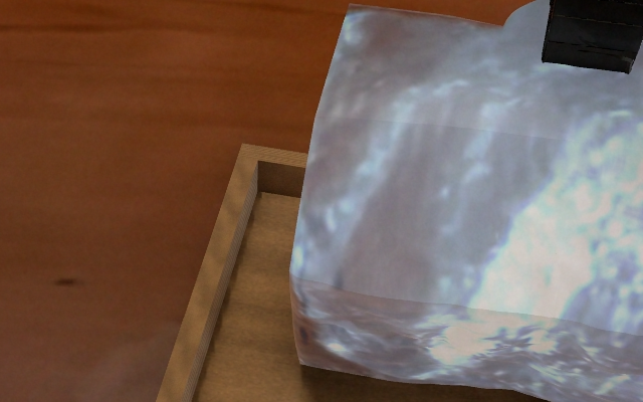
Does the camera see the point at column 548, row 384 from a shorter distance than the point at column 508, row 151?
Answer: no
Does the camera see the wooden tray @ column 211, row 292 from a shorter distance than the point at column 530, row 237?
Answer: no
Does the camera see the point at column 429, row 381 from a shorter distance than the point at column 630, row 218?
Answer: no
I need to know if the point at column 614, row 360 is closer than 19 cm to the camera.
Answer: no
